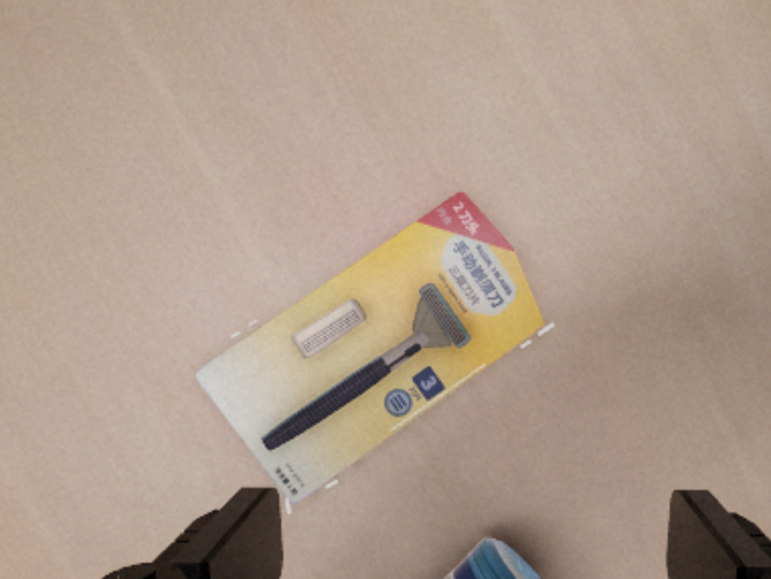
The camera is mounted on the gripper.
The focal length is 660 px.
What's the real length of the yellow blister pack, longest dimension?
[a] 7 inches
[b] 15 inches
[a] 7 inches
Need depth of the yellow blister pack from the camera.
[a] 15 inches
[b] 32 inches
[a] 15 inches
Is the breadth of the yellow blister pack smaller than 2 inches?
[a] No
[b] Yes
[a] No
